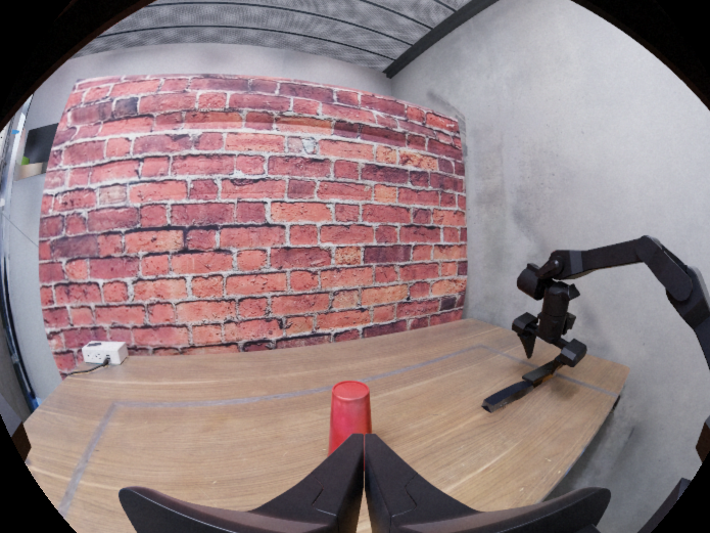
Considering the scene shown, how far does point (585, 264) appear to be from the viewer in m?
0.347

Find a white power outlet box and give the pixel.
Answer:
[106,354]

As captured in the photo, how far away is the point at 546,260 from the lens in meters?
0.787

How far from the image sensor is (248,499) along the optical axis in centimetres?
25.0

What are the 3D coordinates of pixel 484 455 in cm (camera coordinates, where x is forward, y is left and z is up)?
(33.1, -20.8, -31.0)

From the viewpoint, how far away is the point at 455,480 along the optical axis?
0.290 metres

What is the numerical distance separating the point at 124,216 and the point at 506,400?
3.489ft

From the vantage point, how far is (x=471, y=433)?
1.295ft

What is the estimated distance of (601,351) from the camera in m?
0.572

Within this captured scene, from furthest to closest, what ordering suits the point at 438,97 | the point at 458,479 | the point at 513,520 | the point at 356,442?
the point at 438,97 > the point at 458,479 > the point at 356,442 > the point at 513,520

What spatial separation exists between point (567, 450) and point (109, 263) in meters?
1.150

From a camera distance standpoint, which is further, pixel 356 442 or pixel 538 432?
pixel 538 432

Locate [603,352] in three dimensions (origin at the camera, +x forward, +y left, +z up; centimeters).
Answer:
(56.4, -77.5, -27.4)

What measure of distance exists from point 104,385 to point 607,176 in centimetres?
150.3

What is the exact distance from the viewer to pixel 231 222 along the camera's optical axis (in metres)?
0.706

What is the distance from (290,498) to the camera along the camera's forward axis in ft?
0.131

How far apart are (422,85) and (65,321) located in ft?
6.558

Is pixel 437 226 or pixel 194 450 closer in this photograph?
pixel 194 450
